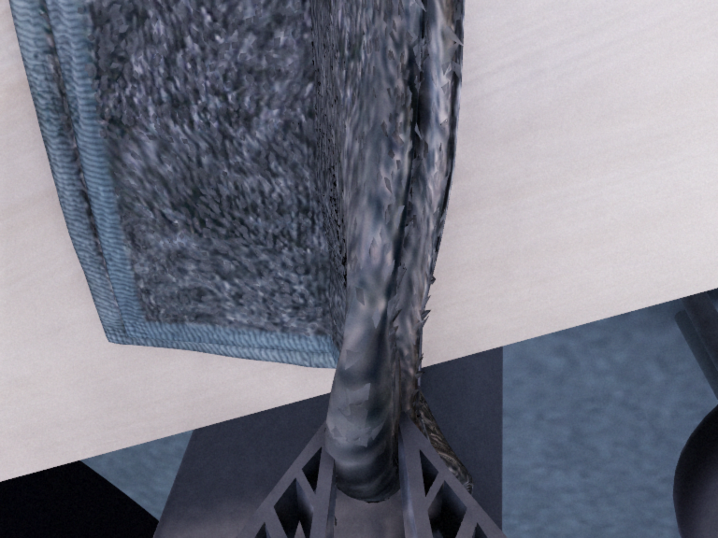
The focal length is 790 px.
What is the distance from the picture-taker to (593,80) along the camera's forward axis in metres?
0.181

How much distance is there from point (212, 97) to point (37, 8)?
44 millimetres

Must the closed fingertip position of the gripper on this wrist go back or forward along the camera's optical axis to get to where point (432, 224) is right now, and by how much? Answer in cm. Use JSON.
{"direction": "back", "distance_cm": 1.8}

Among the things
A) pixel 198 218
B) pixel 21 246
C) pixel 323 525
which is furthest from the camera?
pixel 21 246

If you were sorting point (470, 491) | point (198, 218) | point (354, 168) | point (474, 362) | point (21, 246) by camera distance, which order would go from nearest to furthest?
point (354, 168), point (470, 491), point (198, 218), point (21, 246), point (474, 362)

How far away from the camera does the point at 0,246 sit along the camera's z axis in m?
0.242

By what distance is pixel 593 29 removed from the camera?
0.568 ft

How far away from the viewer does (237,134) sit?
19.4 centimetres

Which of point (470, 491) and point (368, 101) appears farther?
point (470, 491)

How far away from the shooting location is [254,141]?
19.5 cm

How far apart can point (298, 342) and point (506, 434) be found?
1032 mm

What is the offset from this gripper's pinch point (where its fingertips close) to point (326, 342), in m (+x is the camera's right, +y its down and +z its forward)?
(-0.011, -0.003, 0.104)

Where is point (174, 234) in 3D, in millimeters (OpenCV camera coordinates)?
(-51, -9, 219)

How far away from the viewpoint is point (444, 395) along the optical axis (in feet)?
1.102

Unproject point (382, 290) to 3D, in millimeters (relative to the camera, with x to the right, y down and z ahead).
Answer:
(4, 3, 123)

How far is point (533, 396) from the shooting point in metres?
1.151

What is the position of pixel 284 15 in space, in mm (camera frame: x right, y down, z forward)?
(-16, -55, 172)

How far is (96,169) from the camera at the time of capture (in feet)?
0.680

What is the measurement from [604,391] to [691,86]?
1008 mm

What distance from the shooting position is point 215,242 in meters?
0.219

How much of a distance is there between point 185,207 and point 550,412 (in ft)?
3.400

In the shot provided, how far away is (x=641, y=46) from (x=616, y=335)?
93.2cm

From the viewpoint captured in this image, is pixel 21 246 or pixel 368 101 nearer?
pixel 368 101

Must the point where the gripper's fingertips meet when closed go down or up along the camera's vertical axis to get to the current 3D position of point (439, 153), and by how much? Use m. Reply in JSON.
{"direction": "up", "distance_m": 0.042}

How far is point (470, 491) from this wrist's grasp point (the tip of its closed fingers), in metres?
0.055

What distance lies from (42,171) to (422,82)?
0.480 ft

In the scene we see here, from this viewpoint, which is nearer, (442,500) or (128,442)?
(442,500)
